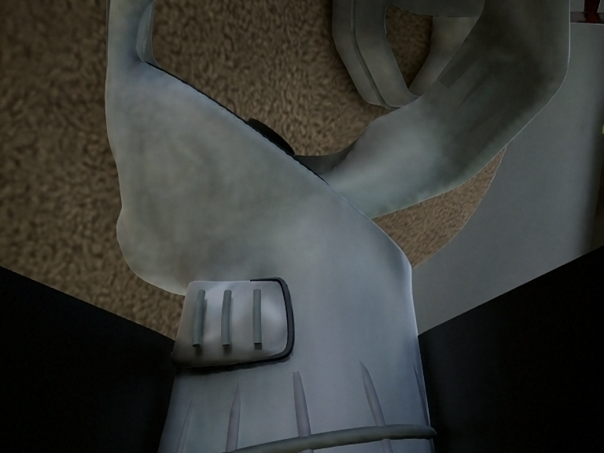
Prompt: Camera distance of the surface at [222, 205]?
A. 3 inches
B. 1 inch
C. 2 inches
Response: A

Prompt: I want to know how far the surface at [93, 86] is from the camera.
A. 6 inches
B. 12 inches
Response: A

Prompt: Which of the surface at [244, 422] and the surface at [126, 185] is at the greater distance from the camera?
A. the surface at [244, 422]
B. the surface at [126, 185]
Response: B

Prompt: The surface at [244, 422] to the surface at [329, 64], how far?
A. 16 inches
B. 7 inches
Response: B

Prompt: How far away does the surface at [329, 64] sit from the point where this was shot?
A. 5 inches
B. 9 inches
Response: B

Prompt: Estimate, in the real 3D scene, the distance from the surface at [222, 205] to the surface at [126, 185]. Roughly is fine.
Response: 1 inch

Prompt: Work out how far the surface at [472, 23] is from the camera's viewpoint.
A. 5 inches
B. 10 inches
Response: B

